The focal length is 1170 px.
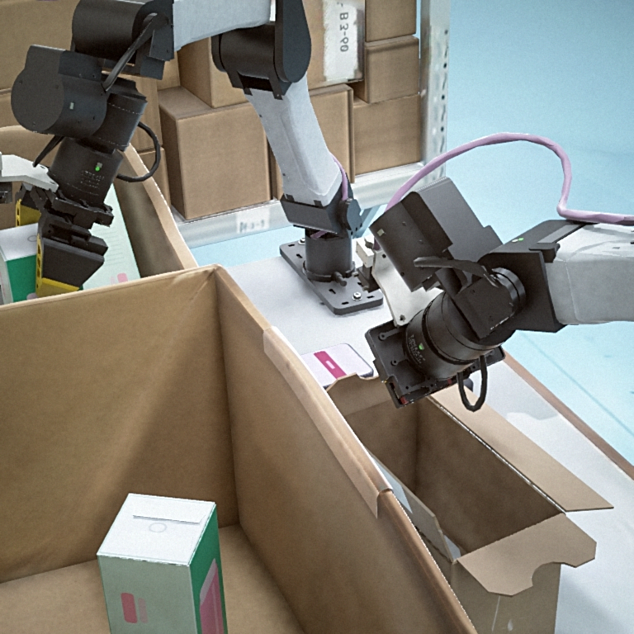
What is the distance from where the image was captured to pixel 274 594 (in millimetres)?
1023

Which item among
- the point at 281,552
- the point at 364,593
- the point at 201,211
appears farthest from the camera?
the point at 201,211

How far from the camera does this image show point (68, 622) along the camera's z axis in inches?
39.45

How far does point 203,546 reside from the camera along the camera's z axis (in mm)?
832

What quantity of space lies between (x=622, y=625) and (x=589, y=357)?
1.76 meters

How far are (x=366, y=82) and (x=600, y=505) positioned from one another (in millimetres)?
1274

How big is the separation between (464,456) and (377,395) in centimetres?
9.4

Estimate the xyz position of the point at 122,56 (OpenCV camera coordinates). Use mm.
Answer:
(-166, -223, 1002)

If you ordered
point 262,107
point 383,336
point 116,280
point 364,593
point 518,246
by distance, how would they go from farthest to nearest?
point 262,107 → point 116,280 → point 383,336 → point 364,593 → point 518,246

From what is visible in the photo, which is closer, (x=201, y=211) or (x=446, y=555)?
(x=446, y=555)

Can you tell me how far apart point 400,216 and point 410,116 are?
1334 millimetres

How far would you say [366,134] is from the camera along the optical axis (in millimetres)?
2125

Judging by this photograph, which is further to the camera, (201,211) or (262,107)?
(201,211)

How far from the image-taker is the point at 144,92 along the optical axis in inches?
73.88

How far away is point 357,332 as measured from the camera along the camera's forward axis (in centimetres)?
143.7

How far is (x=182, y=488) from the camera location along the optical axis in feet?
3.50

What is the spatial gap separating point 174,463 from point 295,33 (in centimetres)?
48.5

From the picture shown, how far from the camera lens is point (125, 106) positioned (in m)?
1.04

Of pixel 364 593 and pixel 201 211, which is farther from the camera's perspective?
pixel 201 211

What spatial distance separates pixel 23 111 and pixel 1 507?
0.34m

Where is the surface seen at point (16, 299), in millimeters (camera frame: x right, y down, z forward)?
(-274, -16, 1072)

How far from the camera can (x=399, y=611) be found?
754 mm

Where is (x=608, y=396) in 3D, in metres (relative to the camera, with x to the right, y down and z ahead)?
(0.644, 0.176, 2.585)
